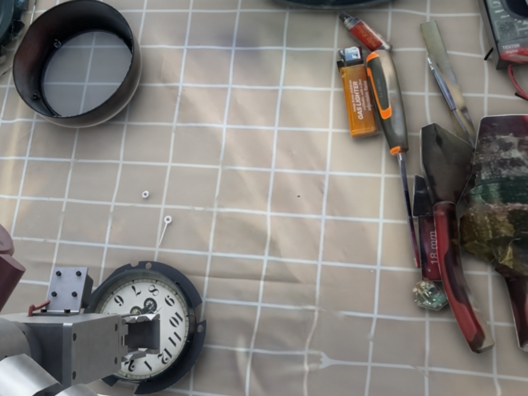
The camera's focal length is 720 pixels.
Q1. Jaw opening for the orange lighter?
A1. 2.4 cm

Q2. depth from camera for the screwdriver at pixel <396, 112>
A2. 65.7 cm

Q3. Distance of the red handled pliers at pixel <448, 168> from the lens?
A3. 63.5 cm

